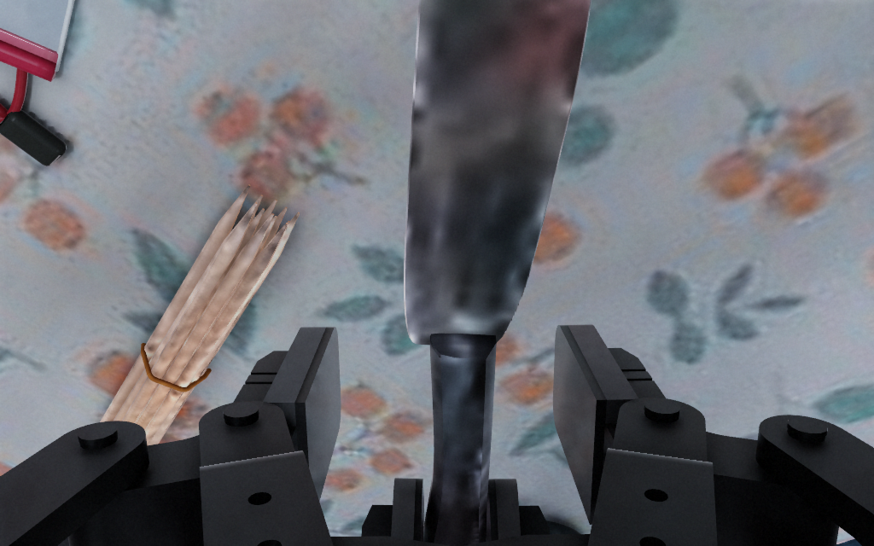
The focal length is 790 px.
How far the fingers are from pixel 831,15, in m?
Answer:
approx. 0.164 m
gripper has to go right for pixel 608,242?
Answer:
yes
Let me know the depth of pixel 543,480. In m, please.
Answer:
approx. 0.376 m
